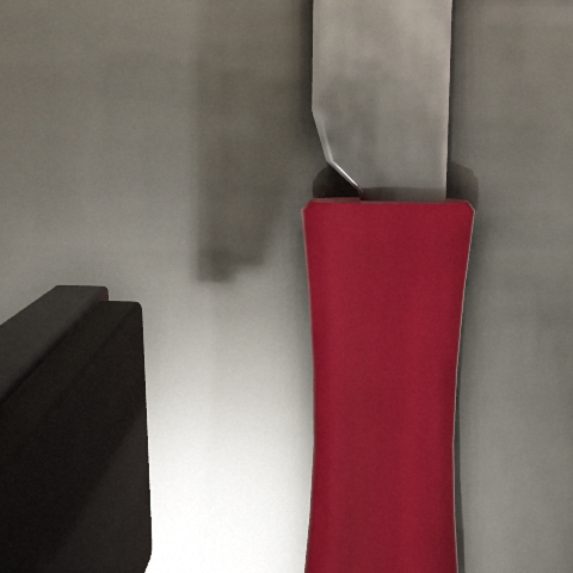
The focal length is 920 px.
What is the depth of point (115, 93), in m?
0.097
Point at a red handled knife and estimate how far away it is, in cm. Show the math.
Pixel: (395, 435)
Edge pixels: (307, 286), (465, 286)
Size in the image = 465 - 307 = 158 px
Actual size ≈ 1.6 cm
Distance = focal length · actual size / size in the image = 920 · 1.6 / 158 = 9.3 cm
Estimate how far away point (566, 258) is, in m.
0.100
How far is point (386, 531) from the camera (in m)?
0.100
